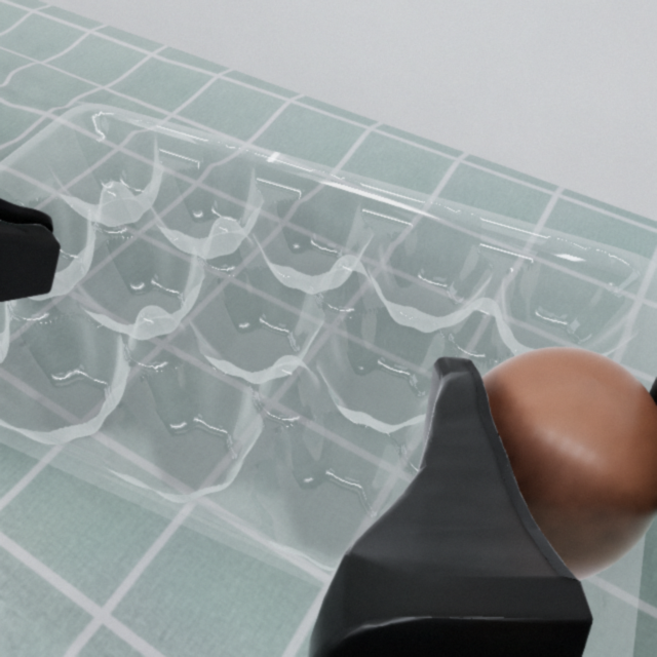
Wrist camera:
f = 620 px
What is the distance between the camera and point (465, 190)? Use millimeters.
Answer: Somewhere near 279 millimeters.
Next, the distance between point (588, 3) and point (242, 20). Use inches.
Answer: Estimated: 6.8 inches.
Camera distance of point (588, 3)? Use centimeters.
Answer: Depth: 23.2 centimeters.
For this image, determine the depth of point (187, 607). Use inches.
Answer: 6.5 inches.
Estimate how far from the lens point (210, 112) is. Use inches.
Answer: It's 12.5 inches away.
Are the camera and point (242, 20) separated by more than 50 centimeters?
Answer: No.
